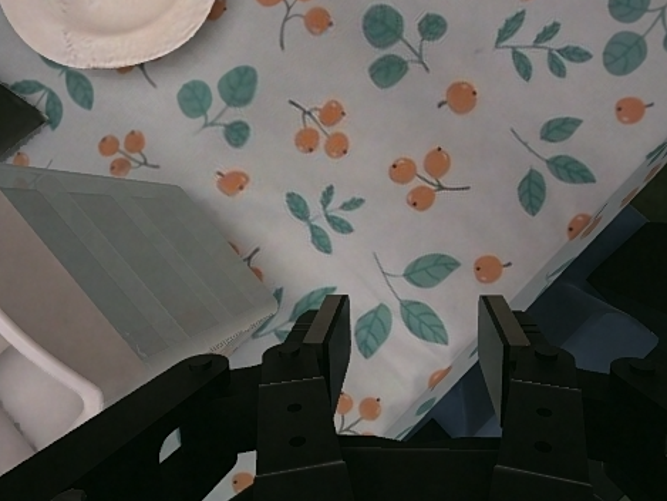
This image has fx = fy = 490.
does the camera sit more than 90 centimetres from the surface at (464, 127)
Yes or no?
no
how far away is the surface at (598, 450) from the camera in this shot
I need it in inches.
4.0
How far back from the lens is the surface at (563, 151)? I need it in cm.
35.8
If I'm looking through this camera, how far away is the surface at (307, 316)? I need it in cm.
14.9
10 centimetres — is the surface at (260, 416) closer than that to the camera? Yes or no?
yes
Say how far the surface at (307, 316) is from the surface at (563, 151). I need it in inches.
11.6
